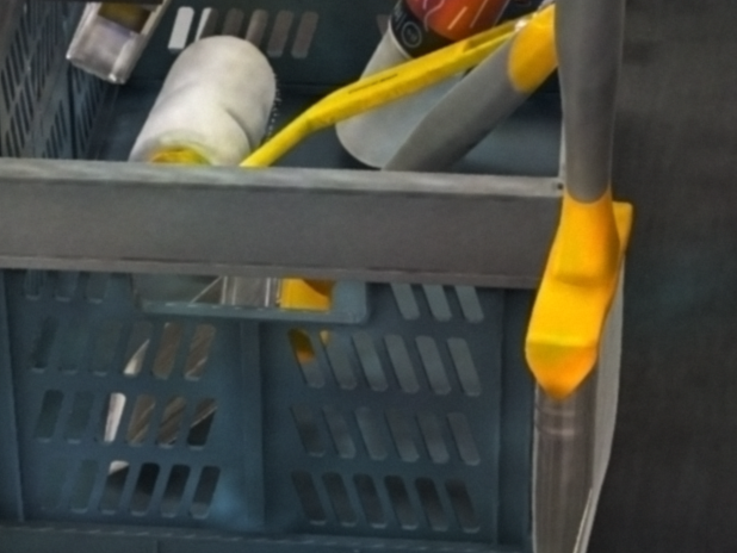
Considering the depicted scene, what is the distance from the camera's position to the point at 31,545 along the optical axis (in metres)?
1.052

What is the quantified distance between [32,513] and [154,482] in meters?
0.051

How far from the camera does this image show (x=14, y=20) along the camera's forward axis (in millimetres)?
1088

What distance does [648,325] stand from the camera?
1.158 m

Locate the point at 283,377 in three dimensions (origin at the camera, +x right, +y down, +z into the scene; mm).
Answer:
(-26, 31, 1011)

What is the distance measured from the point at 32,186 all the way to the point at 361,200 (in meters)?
0.096

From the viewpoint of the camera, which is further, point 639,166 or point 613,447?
point 639,166

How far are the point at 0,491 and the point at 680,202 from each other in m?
0.303

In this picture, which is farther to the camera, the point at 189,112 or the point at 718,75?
the point at 718,75

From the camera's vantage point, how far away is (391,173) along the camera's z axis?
964 mm

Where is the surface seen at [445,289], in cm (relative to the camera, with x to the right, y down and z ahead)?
(2.3, 0.4, 98.7)

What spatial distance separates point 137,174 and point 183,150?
20.8cm

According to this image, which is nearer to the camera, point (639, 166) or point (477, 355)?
point (477, 355)

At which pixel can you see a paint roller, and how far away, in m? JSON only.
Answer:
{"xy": [205, 129], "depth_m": 1.175}

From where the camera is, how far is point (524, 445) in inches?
40.02

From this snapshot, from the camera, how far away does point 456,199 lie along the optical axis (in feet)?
3.145

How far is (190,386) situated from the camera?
1016mm

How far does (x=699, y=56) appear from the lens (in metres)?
1.304
